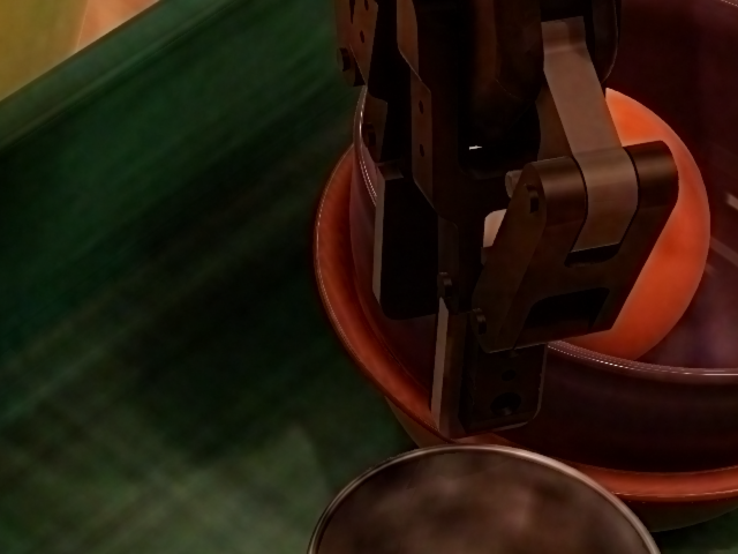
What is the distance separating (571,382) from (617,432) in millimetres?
19

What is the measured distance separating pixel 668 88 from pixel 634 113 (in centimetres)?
7.1

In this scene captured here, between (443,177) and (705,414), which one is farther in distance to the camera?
(705,414)

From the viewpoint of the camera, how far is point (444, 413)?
54.0 centimetres

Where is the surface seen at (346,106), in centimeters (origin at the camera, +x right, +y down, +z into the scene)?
(-0.6, -4.9, 77.2)

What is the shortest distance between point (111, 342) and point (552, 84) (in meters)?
0.27

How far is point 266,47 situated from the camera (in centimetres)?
72.2

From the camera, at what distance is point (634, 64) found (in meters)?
0.72

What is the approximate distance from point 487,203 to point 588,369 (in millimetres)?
113

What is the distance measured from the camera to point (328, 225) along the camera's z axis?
67.5cm

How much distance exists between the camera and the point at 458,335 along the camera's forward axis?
1.725 ft

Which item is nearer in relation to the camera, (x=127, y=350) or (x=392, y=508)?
(x=392, y=508)

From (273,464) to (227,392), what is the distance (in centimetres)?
2.7

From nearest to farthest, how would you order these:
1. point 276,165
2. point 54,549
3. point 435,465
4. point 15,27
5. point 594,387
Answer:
point 435,465 → point 594,387 → point 54,549 → point 15,27 → point 276,165

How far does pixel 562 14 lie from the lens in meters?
0.46

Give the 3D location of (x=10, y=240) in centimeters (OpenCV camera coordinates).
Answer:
(-9.0, -0.9, 67.2)

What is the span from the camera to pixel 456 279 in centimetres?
50.8

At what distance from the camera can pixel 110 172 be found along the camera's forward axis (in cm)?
69.2

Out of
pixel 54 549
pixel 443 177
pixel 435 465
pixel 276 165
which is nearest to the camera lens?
pixel 443 177

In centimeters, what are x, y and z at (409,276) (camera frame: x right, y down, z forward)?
(0.9, 0.0, 56.5)

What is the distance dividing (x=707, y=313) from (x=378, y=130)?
0.19 metres

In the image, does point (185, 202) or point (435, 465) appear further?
point (185, 202)

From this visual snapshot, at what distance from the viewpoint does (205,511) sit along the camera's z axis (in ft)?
2.19
